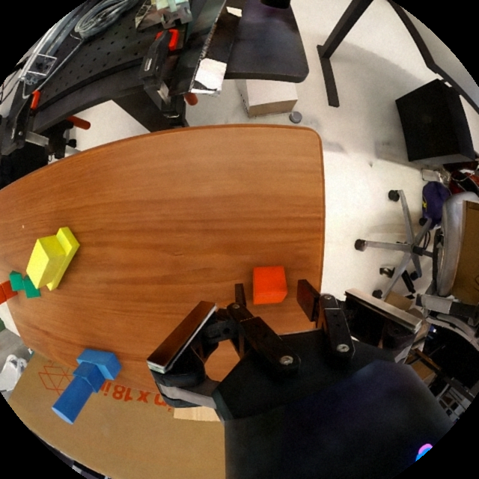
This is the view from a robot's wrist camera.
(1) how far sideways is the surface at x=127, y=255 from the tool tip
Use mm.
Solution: From here, 140 millimetres to the left.
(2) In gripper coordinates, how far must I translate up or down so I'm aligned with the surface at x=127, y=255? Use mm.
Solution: The up/down move of the end effector in its own frame that lines it up with the surface at x=127, y=255 is 27 millimetres up.
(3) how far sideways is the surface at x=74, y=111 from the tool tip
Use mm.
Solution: From here, 268 millimetres to the left.
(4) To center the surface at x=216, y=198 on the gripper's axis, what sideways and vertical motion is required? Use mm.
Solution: Move 47 millimetres to the left and 79 millimetres up.
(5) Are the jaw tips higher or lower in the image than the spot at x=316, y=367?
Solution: In the image, the jaw tips appear higher than the spot at x=316, y=367.
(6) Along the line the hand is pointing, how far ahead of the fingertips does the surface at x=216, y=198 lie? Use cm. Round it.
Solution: I'd say 2 centimetres.
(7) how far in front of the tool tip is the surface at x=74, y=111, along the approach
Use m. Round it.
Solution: Around 0.05 metres to go.
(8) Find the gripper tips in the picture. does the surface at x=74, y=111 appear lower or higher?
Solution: In the picture, the surface at x=74, y=111 appears higher than the gripper tips.
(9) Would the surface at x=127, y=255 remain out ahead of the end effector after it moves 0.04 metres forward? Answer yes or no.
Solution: No.
